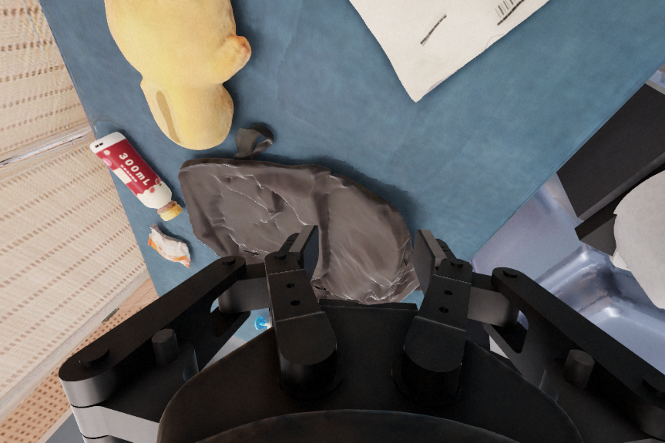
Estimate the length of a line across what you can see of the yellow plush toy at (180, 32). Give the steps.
True span: about 11.8 cm
Opposite edges: (121, 53), (233, 14)
Apparent span = sqrt((233 - 121)^2 + (53 - 14)^2) = 119 px
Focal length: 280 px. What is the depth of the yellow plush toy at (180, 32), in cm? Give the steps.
Distance from the camera = focal length * true span / apparent span = 280 * 11.8 / 119 = 27.8 cm
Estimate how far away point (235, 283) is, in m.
0.105
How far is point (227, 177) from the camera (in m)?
0.465
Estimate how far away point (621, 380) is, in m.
0.062
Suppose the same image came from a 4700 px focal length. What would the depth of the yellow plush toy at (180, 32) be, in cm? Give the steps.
Distance from the camera = focal length * true span / apparent span = 4700 * 11.8 / 119 = 466.1 cm
